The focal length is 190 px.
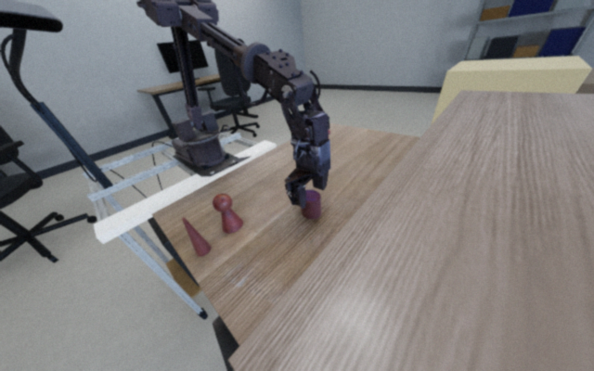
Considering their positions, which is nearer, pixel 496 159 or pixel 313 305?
pixel 313 305

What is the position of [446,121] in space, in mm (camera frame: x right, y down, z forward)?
(247, -106, 315)

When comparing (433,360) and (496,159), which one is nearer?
(433,360)

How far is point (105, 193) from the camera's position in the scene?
551 mm

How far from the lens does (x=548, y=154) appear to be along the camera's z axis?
0.21 metres

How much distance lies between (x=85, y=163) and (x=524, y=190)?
826 mm

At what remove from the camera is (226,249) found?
12.42 inches

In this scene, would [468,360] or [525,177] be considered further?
[525,177]

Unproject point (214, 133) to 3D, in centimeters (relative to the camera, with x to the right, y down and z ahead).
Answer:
(-22.5, -14.4, 52.3)

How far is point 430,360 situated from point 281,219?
28.0 centimetres

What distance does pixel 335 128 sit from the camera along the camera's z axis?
68.8 centimetres

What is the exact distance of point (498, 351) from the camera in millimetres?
92

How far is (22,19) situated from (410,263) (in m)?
0.58

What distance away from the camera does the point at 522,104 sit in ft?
1.10

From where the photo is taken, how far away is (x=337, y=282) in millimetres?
126

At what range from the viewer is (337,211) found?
0.36 m

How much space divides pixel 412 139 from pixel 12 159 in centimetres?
212.4
